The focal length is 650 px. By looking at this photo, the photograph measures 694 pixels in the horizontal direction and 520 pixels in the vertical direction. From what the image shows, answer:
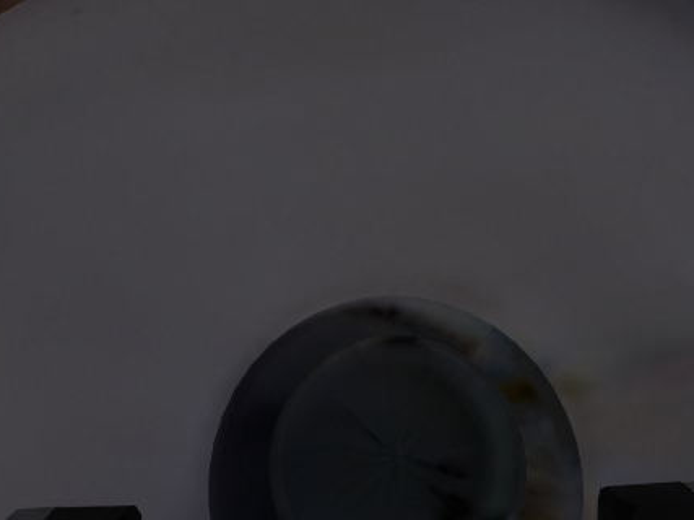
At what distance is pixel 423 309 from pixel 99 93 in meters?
0.084

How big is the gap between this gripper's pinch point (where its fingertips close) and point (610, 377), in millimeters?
50

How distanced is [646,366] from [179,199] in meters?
0.093

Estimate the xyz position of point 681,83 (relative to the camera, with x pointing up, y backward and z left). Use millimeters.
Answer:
(37, -134, -70)

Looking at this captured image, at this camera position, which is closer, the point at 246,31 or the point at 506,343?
the point at 506,343

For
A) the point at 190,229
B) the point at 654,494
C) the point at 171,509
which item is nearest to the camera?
the point at 654,494

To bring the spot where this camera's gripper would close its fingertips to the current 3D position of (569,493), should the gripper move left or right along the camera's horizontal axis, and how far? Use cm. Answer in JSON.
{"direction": "right", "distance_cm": 3.2}

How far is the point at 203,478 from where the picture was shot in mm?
107

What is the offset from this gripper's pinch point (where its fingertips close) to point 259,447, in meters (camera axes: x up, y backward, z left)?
(0.008, -0.016, 0.017)

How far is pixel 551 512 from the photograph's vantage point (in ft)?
0.325

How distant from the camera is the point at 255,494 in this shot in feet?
0.333

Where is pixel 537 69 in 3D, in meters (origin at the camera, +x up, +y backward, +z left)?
(0.041, -0.138, -0.041)

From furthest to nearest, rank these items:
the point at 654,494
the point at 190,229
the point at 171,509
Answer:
the point at 190,229 > the point at 171,509 > the point at 654,494

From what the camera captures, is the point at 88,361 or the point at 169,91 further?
the point at 169,91

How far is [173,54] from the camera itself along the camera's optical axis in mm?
143

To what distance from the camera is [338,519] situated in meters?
0.079

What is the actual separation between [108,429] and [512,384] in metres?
0.069

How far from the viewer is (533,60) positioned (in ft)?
0.454

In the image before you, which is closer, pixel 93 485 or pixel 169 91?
pixel 93 485

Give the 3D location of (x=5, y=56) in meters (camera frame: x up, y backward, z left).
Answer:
(0.045, -0.147, 0.076)

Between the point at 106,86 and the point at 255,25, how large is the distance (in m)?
0.035

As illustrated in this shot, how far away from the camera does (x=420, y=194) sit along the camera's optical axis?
0.417 feet

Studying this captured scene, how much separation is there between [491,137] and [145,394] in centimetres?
8.3

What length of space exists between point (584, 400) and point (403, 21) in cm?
8.9

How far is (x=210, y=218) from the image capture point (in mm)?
128

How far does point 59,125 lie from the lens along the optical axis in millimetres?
138
